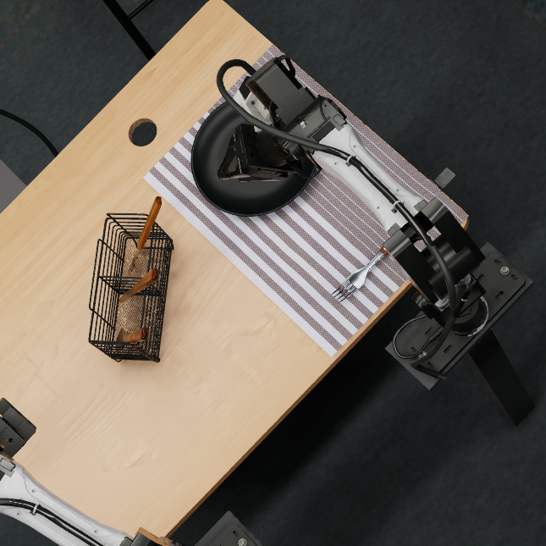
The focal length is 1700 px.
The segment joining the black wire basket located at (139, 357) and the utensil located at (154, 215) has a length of 0.23 m.
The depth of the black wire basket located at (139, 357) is 2.62 m.
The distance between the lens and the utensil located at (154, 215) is 2.56 m.
